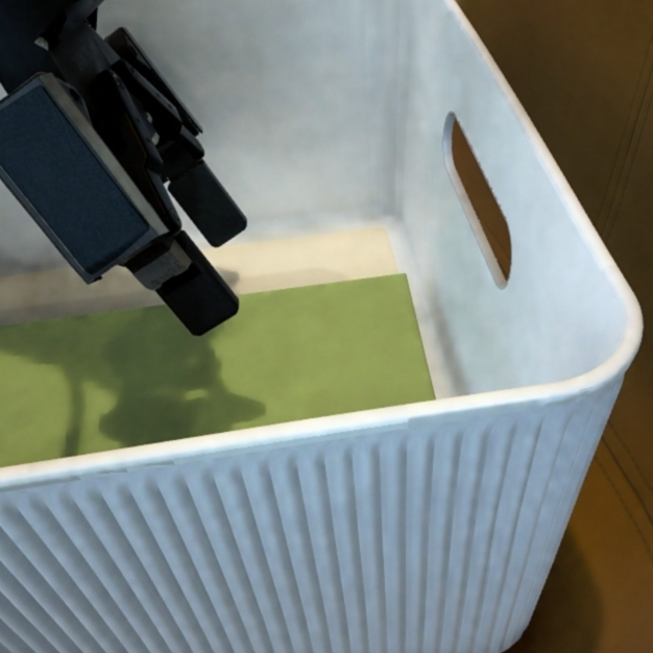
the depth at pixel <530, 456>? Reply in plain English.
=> Around 17.1cm.
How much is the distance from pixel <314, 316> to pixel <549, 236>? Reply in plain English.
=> Roughly 16.0cm in a straight line.
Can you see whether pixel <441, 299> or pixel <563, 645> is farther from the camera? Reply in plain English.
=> My answer is pixel <441, 299>.
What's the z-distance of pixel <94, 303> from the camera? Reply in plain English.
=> I'd say 42.8cm.
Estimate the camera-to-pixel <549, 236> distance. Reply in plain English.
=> Looks like 21.5cm.
